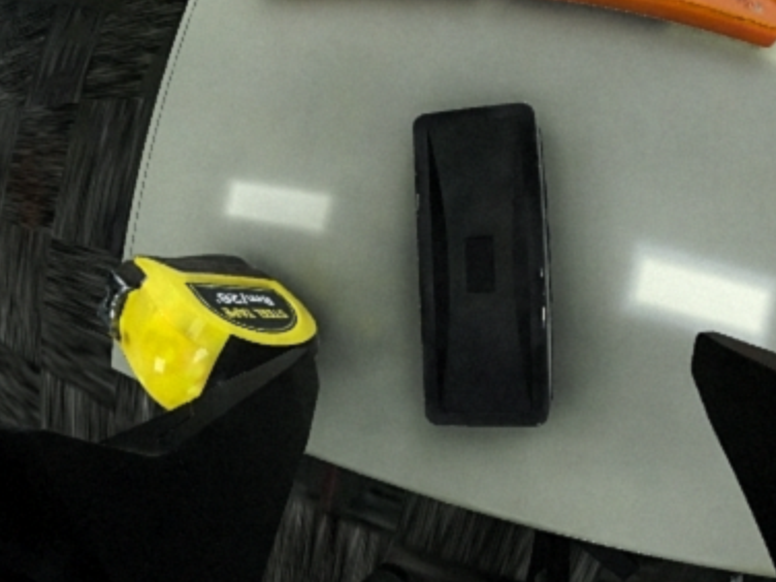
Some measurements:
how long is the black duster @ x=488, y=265 12.2 centimetres
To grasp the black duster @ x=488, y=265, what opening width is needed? 5.0 centimetres
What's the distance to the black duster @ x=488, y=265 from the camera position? 18.5 centimetres
